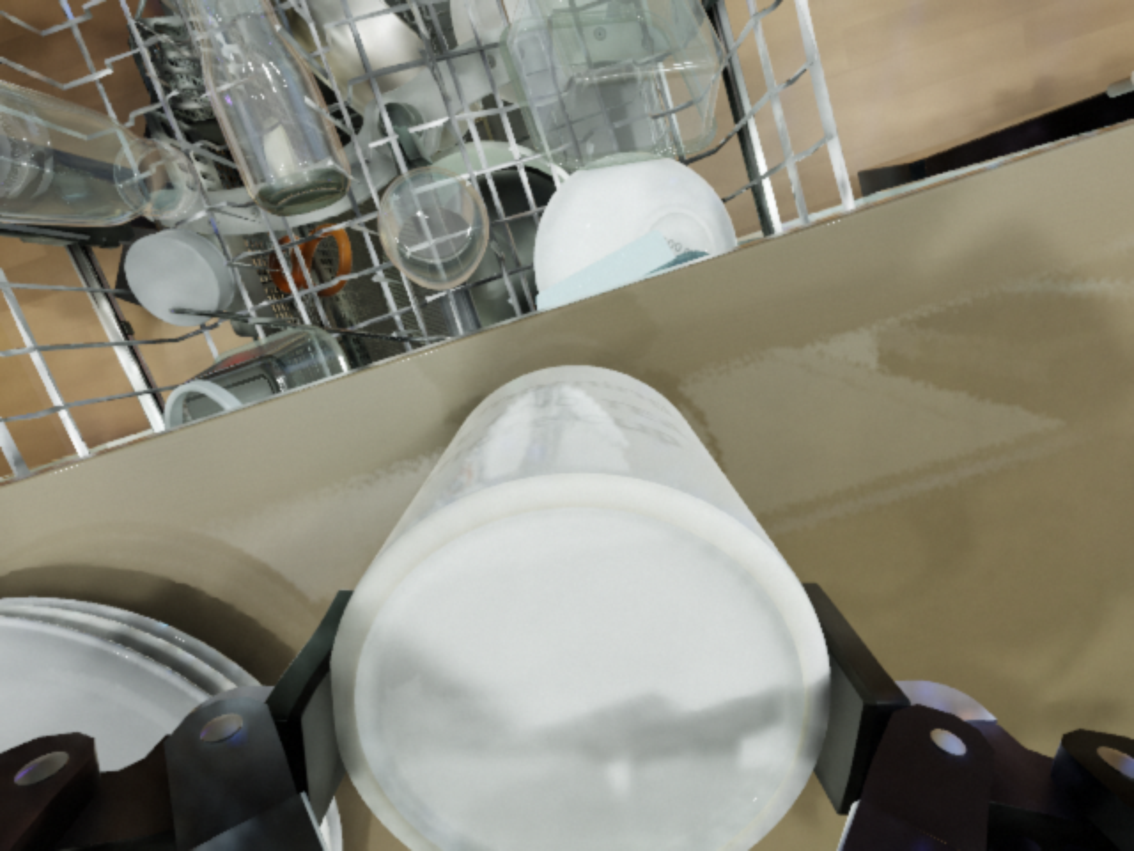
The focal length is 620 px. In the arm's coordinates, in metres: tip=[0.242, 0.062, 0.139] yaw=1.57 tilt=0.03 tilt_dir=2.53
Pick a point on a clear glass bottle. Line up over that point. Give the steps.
Clear glass bottle: at (101, 169)
Where the gripper would land: (568, 475)
Gap right in the picture ≈ -0.283 m
Gap up in the picture ≈ 0.136 m
Picture right, in the arm's axes = (cos(yaw), sin(yaw)) = (cos(1.57), sin(1.57)) = (0.001, 1.000)
Picture up, in the arm's axes = (-sin(yaw), cos(yaw)) = (-1.000, 0.001)
Move = gap right × picture right + gap up × picture up = -0.283 × (0.001, 1.000) + 0.136 × (-1.000, 0.001) = (-0.136, -0.283) m
Goal = tip + move = (0.242, 0.062) + (-0.136, -0.283) = (0.106, -0.221) m
Length of the move = √((-0.136)² + (-0.283)²) = 0.314 m
Already lined up (within 0.02 m)? 0.314 ≥ 0.02, so no
